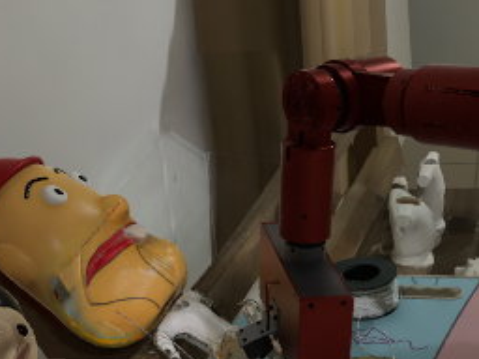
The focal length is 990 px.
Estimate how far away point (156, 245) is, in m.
1.048
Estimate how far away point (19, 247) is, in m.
0.981
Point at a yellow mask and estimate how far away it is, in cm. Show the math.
Position in the image: (96, 253)
Opposite edges: (25, 291), (107, 194)
Apparent span = √((107 − 25)² + (291 − 194)²) = 127 px
True span ≈ 13.2 cm
Distance from the camera = focal length × true span / apparent span = 990 × 13.2 / 127 = 102.9 cm
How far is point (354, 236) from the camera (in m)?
1.740
